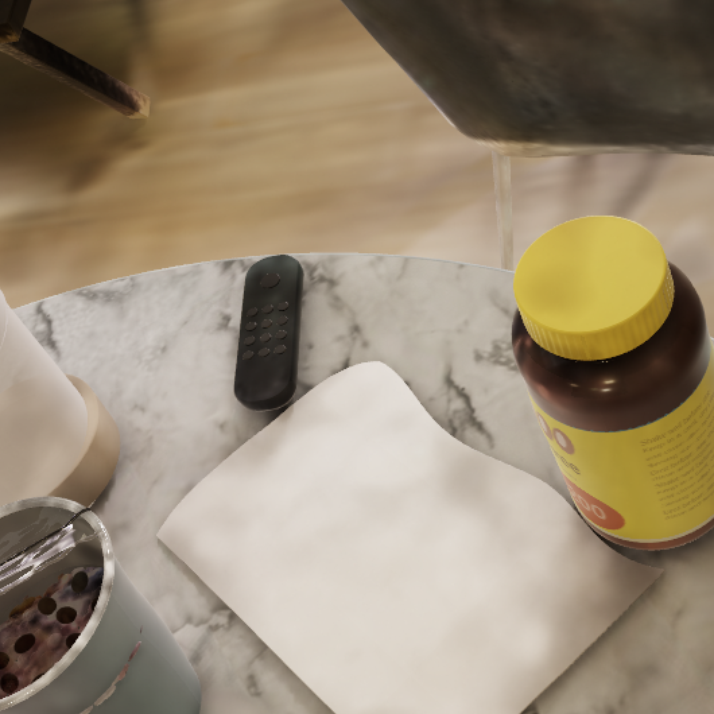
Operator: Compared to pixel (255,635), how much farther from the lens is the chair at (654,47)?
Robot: In this image, the chair at (654,47) is behind pixel (255,635) by roughly 347 millimeters.
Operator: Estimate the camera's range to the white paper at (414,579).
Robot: The camera depth at the white paper at (414,579) is 631 millimeters.
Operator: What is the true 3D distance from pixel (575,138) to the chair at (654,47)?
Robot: Between pixel (575,138) and the chair at (654,47), the distance is 191 millimeters.
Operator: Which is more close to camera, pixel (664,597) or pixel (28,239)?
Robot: Of pixel (664,597) and pixel (28,239), the camera is closer to pixel (664,597).
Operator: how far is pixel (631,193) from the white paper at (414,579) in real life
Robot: The real-world distance between the white paper at (414,579) and pixel (631,193) is approximately 1194 millimeters.
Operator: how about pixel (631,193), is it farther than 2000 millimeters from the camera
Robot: nope
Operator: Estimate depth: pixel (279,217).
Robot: Pixel (279,217) appears at a camera distance of 1938 millimeters.
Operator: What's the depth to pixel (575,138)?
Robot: Along the camera's viewing axis, pixel (575,138) is 1179 millimeters out.
